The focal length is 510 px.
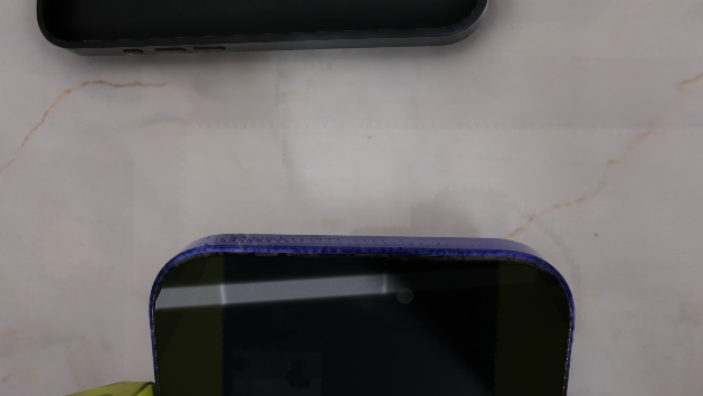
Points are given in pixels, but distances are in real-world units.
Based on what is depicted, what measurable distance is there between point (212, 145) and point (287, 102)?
0.096 ft

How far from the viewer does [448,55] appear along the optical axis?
156mm

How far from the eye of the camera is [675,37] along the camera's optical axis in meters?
0.143

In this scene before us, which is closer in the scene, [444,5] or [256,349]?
[256,349]

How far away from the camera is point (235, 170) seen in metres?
0.168

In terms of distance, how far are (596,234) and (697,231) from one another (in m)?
0.026

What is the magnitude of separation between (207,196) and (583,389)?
129 millimetres

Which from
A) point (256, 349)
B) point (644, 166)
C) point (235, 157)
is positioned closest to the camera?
point (256, 349)

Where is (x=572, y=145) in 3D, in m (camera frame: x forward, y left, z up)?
(0.147, -0.064, 0.015)

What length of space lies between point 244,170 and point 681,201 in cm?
12.9

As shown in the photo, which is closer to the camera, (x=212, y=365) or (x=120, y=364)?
(x=212, y=365)

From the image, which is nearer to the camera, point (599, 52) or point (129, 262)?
point (599, 52)

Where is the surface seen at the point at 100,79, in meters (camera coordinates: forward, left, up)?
(0.180, 0.089, 0.042)

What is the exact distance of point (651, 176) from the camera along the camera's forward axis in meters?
0.143

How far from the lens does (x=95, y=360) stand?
0.574 ft

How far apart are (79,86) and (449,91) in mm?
129

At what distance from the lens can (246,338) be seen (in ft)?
0.282

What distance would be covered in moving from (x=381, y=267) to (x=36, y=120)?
0.162m

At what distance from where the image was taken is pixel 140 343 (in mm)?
172

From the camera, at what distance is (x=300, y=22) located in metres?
0.164

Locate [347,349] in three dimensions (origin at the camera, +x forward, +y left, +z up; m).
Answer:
(0.086, 0.001, -0.025)

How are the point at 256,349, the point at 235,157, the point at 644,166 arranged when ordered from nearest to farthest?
the point at 256,349
the point at 644,166
the point at 235,157

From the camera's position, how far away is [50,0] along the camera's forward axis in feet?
0.587
